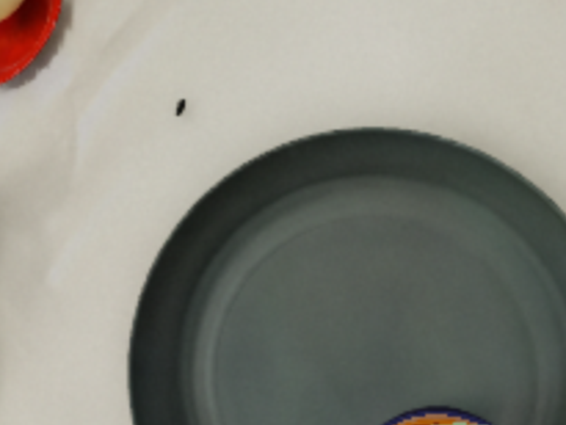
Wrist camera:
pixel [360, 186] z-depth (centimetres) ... 28.8
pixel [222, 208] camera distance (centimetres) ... 28.9
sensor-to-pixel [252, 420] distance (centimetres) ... 28.2
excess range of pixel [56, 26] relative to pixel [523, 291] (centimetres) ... 13.2
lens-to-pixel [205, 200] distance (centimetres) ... 28.0
